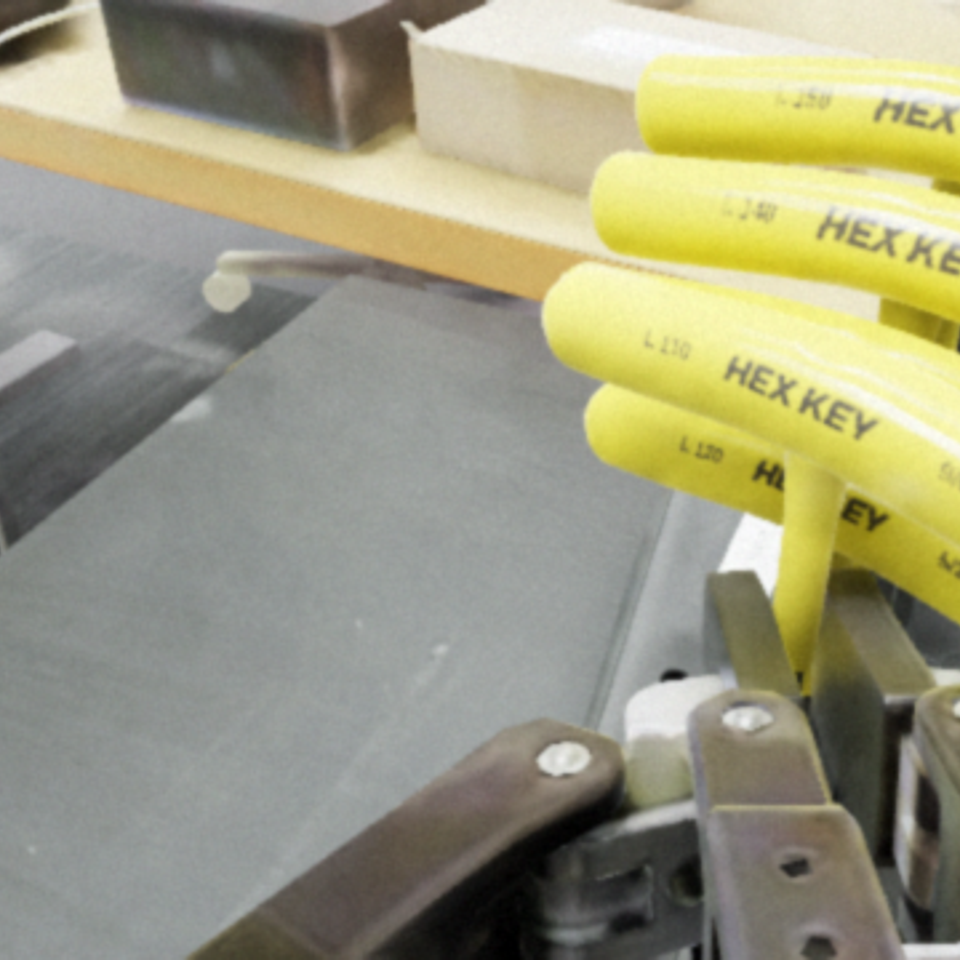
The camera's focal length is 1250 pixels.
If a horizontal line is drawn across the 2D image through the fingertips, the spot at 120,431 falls above it.
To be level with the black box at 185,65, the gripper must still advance 390 mm.
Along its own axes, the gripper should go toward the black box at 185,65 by 180 mm left and 68 mm up.
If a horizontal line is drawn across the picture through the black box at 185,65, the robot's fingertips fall below it.
